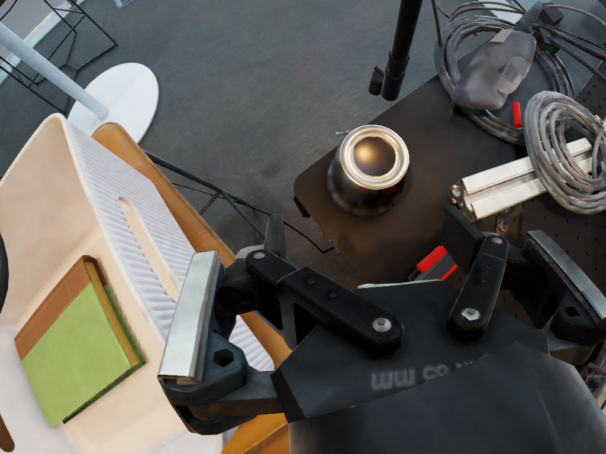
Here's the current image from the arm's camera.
Looking at this photo, what's the depth of the wire-legged furniture at [108, 36] (inches)? Round it.
Measured from the camera, the wire-legged furniture at [108, 36] is 47 inches away.
Quick one: depth of the green rectangular block (inches)? Round it.
The green rectangular block lies at roughly 12 inches from the camera.
teleop here, will the steel cup fit between the pads at 1 inch open?
no
Find the distance between the steel cup and the camera. Answer in inches. Round it.
The steel cup is at a depth of 9 inches.
